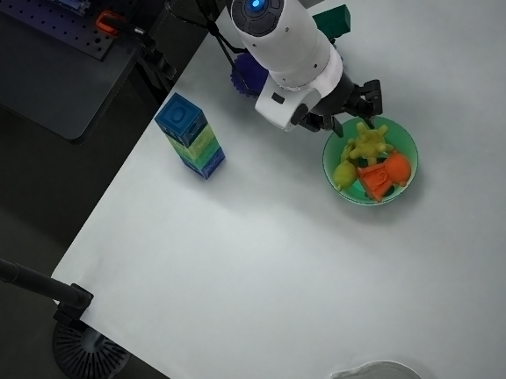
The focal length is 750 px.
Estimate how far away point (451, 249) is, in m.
1.212
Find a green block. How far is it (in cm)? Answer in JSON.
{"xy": [200, 160], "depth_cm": 124.7}
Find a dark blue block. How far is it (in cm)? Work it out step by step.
Location: (191, 122)
Edge pixels: (163, 106), (199, 134)
Apparent span = √((199 − 163)² + (134 − 106)²) = 46 px
Physical span ≈ 7.3 cm
Depth = focal length × physical span ÷ apparent span = 750 × 7.3 ÷ 46 = 119.0 cm
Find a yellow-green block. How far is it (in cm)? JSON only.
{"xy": [194, 153], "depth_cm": 120.0}
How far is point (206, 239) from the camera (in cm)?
128.7
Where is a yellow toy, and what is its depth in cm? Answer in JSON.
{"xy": [345, 172], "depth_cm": 119.8}
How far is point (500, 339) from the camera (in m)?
1.159
